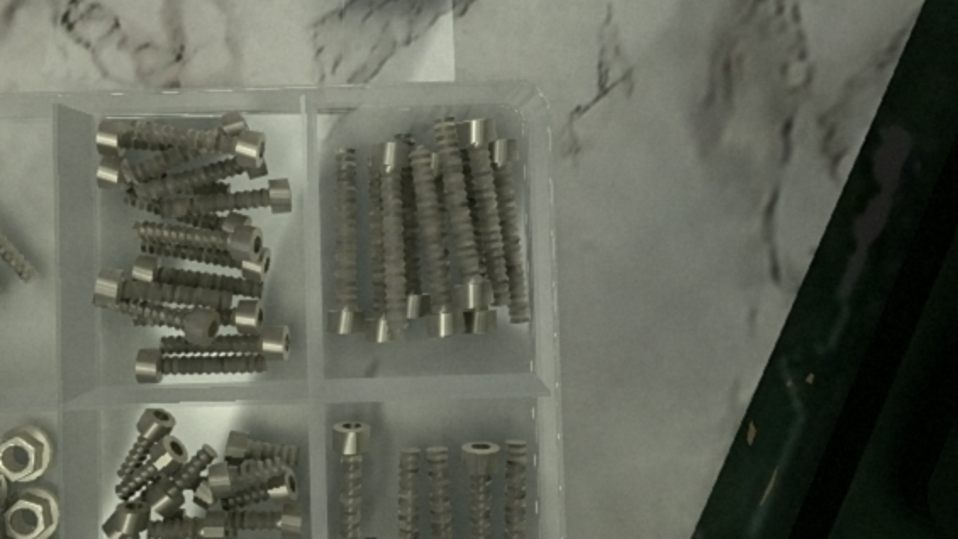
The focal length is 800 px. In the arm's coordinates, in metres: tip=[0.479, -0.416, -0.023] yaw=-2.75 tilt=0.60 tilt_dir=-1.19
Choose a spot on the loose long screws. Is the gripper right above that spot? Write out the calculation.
Loose long screws: pixel (468, 207)
Spot straight below the gripper: (479, 433)
Offset right in the picture ≈ -0.002 m
Offset up in the picture ≈ 0.050 m
Picture right, in the arm's axes = (cos(yaw), sin(yaw)) = (cos(-2.75), sin(-2.75)) = (-0.924, -0.382)
Picture up, in the arm's axes = (-sin(yaw), cos(yaw)) = (0.382, -0.924)
Move = offset right × picture right + offset up × picture up = -0.002 × (-0.924, -0.382) + 0.050 × (0.382, -0.924) = (0.021, -0.045) m
New position = tip + move = (0.479, -0.416) + (0.021, -0.045) = (0.500, -0.461) m
Length of the move = √(0.021² + (-0.045)²) = 0.050 m
Lined up (within 0.02 m)? 0.050 ≥ 0.02, so no
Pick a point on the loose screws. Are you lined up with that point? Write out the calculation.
Loose screws: pixel (170, 285)
Spot straight below the gripper: (479, 433)
Offset right in the picture ≈ -0.065 m
Offset up in the picture ≈ 0.033 m
Picture right, in the arm's axes = (cos(yaw), sin(yaw)) = (cos(-2.75), sin(-2.75)) = (-0.924, -0.382)
Picture up, in the arm's axes = (-sin(yaw), cos(yaw)) = (0.382, -0.924)
Move = offset right × picture right + offset up × picture up = -0.065 × (-0.924, -0.382) + 0.033 × (0.382, -0.924) = (0.073, -0.006) m
New position = tip + move = (0.479, -0.416) + (0.073, -0.006) = (0.552, -0.422) m
Length of the move = √(0.073² + (-0.006)²) = 0.073 m
Lined up (within 0.02 m)? 0.073 ≥ 0.02, so no
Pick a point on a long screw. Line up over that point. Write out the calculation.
Long screw: pixel (351, 438)
Spot straight below the gripper: (479, 433)
Offset right in the picture ≈ -0.027 m
Offset up in the picture ≈ 0.002 m
Picture right, in the arm's axes = (cos(yaw), sin(yaw)) = (cos(-2.75), sin(-2.75)) = (-0.924, -0.382)
Picture up, in the arm's axes = (-sin(yaw), cos(yaw)) = (0.382, -0.924)
Move = offset right × picture right + offset up × picture up = -0.027 × (-0.924, -0.382) + 0.002 × (0.382, -0.924) = (0.026, 0.008) m
New position = tip + move = (0.479, -0.416) + (0.026, 0.008) = (0.505, -0.408) m
Length of the move = √(0.026² + 0.008²) = 0.027 m
Lined up before the move (within 0.02 m)? 0.027 ≥ 0.02, so no
